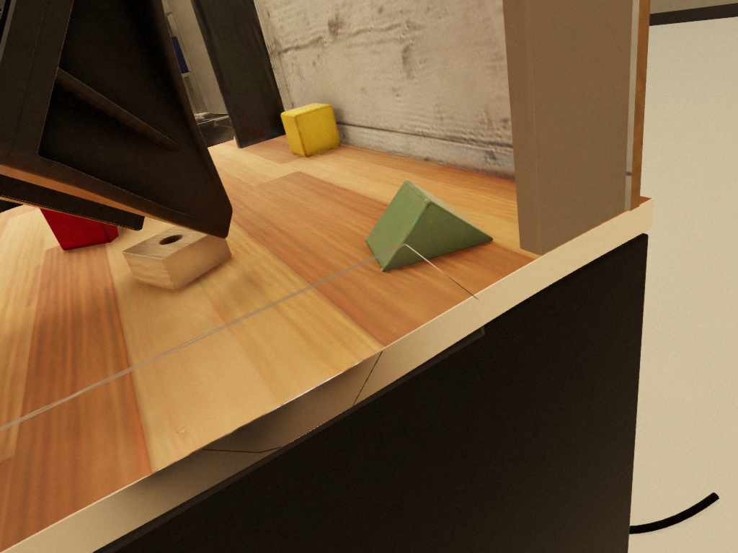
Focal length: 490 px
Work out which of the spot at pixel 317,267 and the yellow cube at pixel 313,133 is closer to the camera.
The spot at pixel 317,267
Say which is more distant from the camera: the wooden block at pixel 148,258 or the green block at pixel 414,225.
The wooden block
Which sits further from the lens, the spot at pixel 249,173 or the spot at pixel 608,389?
The spot at pixel 249,173
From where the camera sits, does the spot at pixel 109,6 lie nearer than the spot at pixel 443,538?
Yes
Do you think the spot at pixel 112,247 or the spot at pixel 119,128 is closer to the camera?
The spot at pixel 119,128
